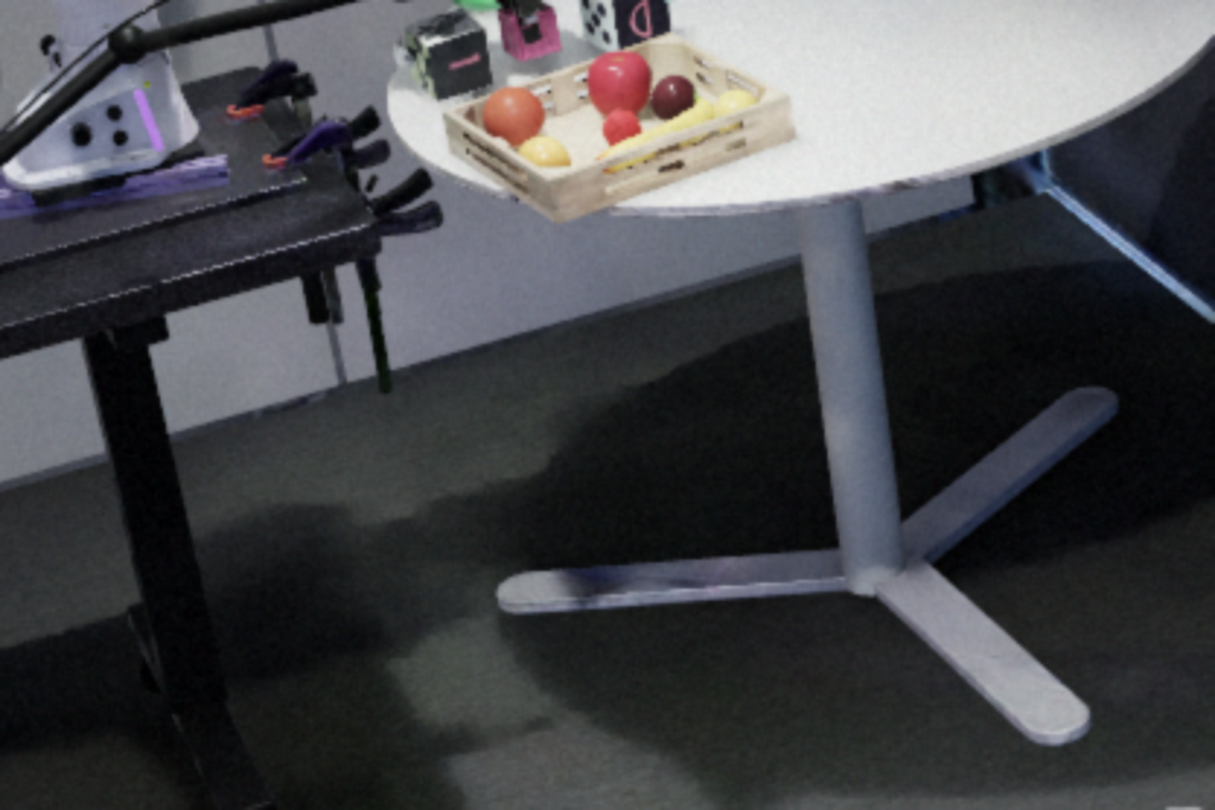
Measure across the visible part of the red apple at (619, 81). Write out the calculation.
True span ~ 7.5 cm
Endpoints: (586, 85), (652, 79)
Apparent span = sqrt((652 - 586)**2 + (85 - 79)**2) = 66 px
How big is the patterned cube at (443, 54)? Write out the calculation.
True span ~ 9.9 cm
Endpoints: (431, 18), (457, 96)
Apparent span = sqrt((457 - 431)**2 + (96 - 18)**2) = 82 px
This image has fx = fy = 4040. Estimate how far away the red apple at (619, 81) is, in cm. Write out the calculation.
Distance = focal length * true span / apparent span = 4040 * 7.5 / 66 = 459.1 cm
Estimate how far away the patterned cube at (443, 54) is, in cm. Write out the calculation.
Distance = focal length * true span / apparent span = 4040 * 9.9 / 82 = 487.8 cm
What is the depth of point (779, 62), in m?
4.676
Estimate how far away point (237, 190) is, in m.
4.484
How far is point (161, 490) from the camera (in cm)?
469.6
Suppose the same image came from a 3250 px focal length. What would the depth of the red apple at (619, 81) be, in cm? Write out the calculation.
Distance = focal length * true span / apparent span = 3250 * 7.5 / 66 = 369.3 cm
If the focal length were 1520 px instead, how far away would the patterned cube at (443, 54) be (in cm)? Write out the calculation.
Distance = focal length * true span / apparent span = 1520 * 9.9 / 82 = 183.5 cm
